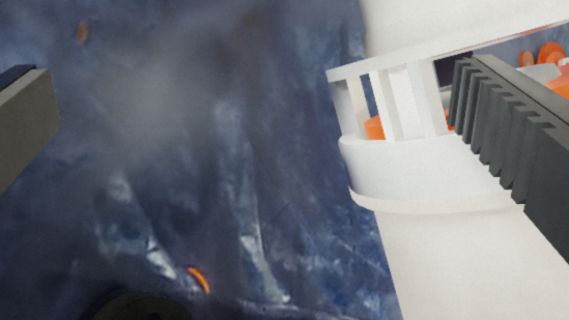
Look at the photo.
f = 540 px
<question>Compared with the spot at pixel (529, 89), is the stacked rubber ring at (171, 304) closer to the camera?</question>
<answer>No.</answer>
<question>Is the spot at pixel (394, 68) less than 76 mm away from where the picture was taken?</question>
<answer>No.</answer>
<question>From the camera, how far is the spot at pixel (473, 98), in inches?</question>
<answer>3.5 in.</answer>
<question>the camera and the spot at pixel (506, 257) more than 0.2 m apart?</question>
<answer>No.</answer>
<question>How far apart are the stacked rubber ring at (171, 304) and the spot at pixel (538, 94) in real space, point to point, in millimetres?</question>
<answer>309 mm.</answer>
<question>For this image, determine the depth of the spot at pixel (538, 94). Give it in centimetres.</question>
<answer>7.8 cm.</answer>
